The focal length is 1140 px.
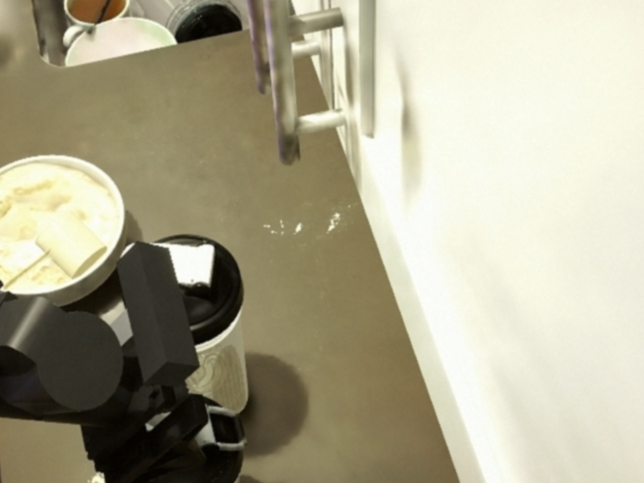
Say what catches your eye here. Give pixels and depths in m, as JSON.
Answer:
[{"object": "white bowl", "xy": [64, 291], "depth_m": 1.062}, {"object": "scoop", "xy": [64, 250], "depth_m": 1.068}]

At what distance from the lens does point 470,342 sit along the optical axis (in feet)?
1.586

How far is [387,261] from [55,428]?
556 millimetres

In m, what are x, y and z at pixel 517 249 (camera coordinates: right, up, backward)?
(0.066, -0.003, -0.381)

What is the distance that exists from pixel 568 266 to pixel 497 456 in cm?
17.1

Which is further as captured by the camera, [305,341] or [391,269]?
[305,341]

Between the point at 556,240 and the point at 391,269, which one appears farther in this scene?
the point at 391,269

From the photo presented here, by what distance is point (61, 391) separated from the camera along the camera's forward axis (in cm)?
64.0

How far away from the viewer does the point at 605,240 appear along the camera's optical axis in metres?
0.299

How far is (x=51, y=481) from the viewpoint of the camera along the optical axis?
102.2 centimetres

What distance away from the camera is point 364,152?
595mm

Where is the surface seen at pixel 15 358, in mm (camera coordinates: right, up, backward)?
(-172, -66, -638)

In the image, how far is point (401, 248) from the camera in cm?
55.4

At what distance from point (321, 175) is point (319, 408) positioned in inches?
10.74

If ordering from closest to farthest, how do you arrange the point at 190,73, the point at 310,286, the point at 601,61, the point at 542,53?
the point at 601,61, the point at 542,53, the point at 310,286, the point at 190,73

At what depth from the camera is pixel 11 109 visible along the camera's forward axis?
50.17 inches

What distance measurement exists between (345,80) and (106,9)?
3.275 feet

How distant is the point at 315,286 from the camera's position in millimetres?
1129
